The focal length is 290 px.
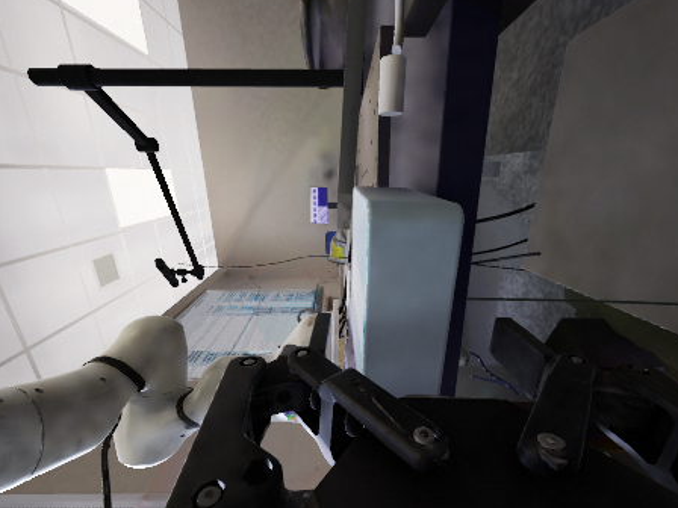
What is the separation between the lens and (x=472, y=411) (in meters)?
0.081

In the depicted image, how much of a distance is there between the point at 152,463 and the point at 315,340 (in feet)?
1.762

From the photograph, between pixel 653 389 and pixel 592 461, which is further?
pixel 653 389

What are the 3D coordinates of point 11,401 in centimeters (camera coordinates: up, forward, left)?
(-16.2, 29.8, 35.2)

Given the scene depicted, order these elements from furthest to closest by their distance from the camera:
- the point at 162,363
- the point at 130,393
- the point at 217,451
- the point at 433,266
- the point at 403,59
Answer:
the point at 162,363 → the point at 130,393 → the point at 403,59 → the point at 433,266 → the point at 217,451

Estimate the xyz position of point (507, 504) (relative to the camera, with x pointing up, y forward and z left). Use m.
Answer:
(-0.052, 0.055, -0.035)

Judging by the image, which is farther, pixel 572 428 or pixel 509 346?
pixel 509 346

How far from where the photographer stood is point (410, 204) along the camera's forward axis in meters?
0.130

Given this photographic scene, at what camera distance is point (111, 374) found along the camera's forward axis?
39.9 centimetres

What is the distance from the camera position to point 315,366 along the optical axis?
97 mm

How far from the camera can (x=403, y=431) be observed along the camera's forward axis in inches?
2.57

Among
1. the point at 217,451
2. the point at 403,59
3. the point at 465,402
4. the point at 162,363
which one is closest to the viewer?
the point at 217,451

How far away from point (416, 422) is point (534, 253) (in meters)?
0.745

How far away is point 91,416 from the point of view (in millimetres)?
349

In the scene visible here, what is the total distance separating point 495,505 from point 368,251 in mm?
93

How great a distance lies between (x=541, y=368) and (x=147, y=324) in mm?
552

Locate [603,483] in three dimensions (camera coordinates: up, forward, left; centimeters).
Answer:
(-5.1, 6.0, -5.9)

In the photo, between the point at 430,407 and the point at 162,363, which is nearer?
the point at 430,407

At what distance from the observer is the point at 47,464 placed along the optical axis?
0.307m

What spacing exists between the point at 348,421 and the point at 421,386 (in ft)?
0.241

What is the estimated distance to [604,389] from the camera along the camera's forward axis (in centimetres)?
9.6

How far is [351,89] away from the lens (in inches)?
20.99

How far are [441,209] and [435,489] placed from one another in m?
0.101
